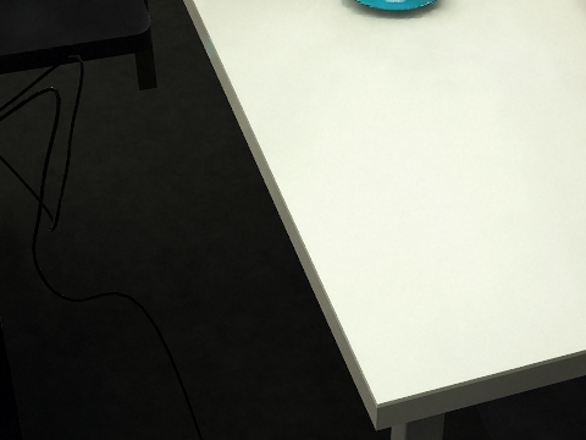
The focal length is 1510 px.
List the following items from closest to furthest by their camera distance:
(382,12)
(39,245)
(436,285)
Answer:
(436,285) < (382,12) < (39,245)

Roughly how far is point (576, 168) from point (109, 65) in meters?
1.470

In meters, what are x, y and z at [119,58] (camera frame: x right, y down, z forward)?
(-0.287, -0.267, 2.499)

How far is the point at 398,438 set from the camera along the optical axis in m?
1.110

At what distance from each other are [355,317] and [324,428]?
0.940m

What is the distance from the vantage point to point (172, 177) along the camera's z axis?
7.499 feet

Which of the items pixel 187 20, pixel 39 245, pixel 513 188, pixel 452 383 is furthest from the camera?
pixel 187 20

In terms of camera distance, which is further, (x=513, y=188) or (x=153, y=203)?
(x=153, y=203)

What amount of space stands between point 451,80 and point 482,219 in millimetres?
161

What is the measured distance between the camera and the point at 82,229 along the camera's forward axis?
2208 mm

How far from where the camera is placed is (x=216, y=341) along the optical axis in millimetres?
2047

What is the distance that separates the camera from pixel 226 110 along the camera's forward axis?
2398mm

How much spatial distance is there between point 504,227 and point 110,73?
4.857ft

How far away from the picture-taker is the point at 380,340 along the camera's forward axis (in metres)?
1.004

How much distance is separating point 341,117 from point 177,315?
0.956 metres

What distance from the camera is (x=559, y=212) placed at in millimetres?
1091

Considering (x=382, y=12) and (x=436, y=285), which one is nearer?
(x=436, y=285)

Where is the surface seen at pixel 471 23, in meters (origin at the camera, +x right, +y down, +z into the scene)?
(0.149, -0.163, 1.256)

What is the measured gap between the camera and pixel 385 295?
40.71 inches

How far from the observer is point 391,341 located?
3.292 ft

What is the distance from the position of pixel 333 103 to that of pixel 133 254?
102.9cm

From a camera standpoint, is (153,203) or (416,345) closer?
(416,345)

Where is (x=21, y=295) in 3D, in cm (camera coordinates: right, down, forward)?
(-37.9, 10.5, 211.5)
